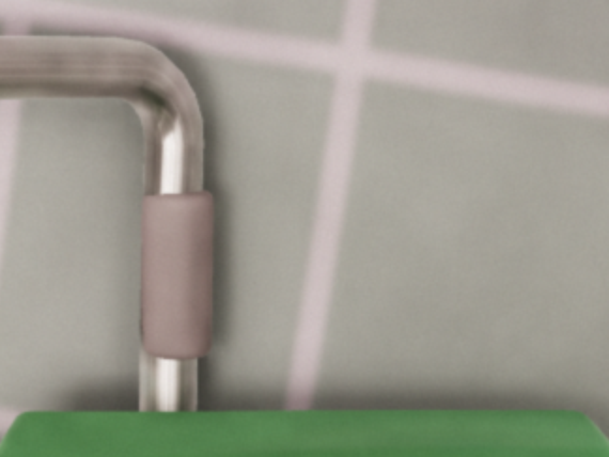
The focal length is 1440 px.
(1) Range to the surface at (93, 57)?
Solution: 0.147 meters
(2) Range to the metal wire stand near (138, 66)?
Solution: 0.151 meters
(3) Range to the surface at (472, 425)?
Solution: 0.152 meters
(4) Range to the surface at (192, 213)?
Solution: 0.156 meters
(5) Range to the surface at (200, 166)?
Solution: 0.158 meters
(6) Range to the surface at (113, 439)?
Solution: 0.148 meters
